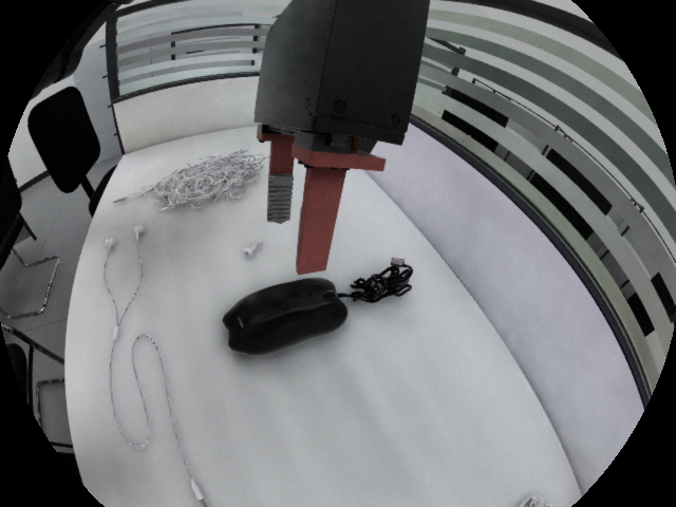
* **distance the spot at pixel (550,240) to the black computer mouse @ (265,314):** 274 millimeters.
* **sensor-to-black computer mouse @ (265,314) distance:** 183 millimeters.
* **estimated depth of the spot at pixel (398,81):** 77 millimeters.
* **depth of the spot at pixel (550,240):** 166 millimeters.
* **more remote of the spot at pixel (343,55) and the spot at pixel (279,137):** The spot at pixel (279,137).
